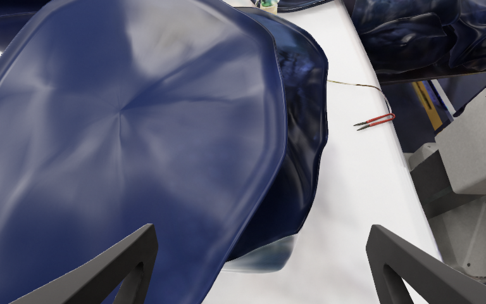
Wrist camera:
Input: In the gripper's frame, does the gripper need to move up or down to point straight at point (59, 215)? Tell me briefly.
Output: Shift down.
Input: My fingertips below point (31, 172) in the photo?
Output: Yes.
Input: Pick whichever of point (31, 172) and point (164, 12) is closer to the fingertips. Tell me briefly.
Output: Pretty sure it's point (31, 172).
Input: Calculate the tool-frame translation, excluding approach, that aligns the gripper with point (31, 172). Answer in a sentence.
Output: The gripper should go 23.4 cm to the left and 6.4 cm down.
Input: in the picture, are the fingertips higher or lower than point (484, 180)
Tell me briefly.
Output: The fingertips are lower in the picture.
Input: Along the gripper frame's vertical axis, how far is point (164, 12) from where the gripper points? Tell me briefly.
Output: Move 8.4 cm up.
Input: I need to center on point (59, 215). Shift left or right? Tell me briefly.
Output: Going by the photo, left.
